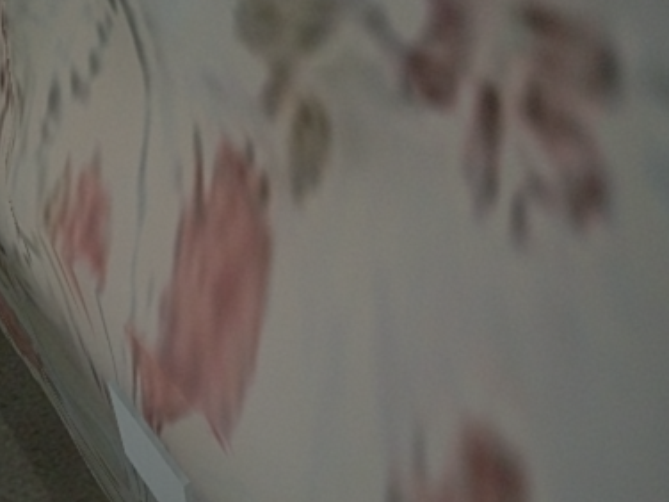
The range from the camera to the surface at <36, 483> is 1.107 meters.
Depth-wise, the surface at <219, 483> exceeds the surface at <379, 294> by 0.041 meters.
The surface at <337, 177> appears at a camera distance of 0.176 meters.
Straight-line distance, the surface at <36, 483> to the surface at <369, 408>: 1.175 meters.
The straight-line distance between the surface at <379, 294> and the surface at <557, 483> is 0.059 meters.
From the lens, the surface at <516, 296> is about 0.150 meters away.
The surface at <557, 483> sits 0.143 meters from the camera.
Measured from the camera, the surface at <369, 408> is 0.163 meters away.
